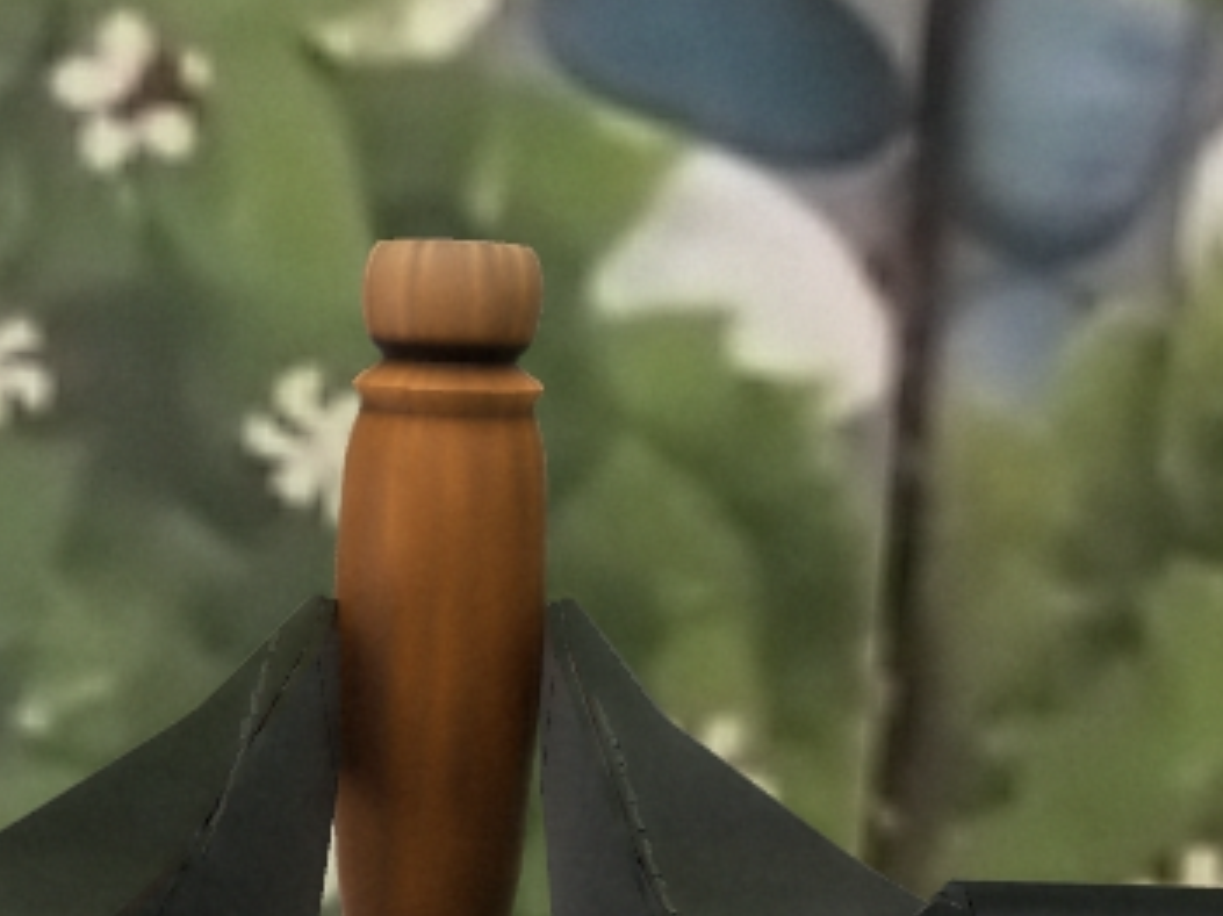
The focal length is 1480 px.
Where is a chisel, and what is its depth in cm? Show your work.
Position in the image: (430, 750)
Opposite edges: (335, 839), (526, 839)
Size in the image = 526 - 335 = 191 px
True size ≈ 1.9 cm
Depth = focal length × true size / size in the image = 1480 × 1.9 / 191 = 14.7 cm
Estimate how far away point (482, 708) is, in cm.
14.0
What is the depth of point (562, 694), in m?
0.119
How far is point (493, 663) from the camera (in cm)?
14.0
